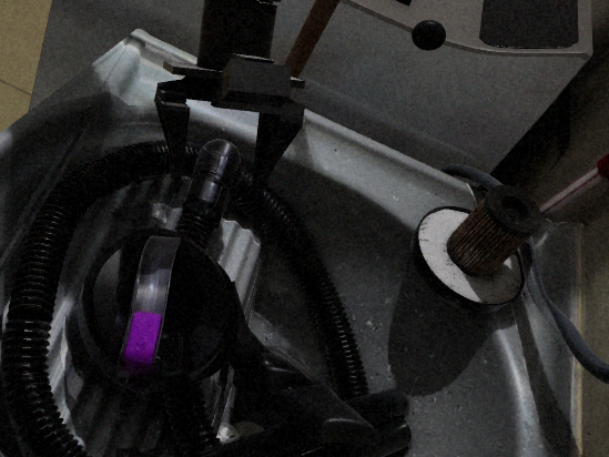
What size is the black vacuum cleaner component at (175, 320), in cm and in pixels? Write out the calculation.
Physical size ≈ 15.2 cm
Endpoints: (84, 283), (234, 345)
Apparent size = √((234 - 84)² + (345 - 283)²) = 162 px
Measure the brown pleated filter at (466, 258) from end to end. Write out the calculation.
Physical size ≈ 12.6 cm
Endpoints: (420, 276), (536, 232)
Apparent size = √((536 - 420)² + (276 - 232)²) = 124 px
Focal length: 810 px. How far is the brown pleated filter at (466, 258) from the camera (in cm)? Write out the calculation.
Distance from the camera = focal length × physical size / apparent size = 810 × 12.6 / 124 = 82.3 cm
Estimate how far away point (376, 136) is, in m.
1.15
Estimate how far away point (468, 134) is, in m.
1.10
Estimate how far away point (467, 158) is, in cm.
113.0
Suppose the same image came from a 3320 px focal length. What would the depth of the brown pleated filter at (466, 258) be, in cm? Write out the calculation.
Distance from the camera = focal length × physical size / apparent size = 3320 × 12.6 / 124 = 337.4 cm
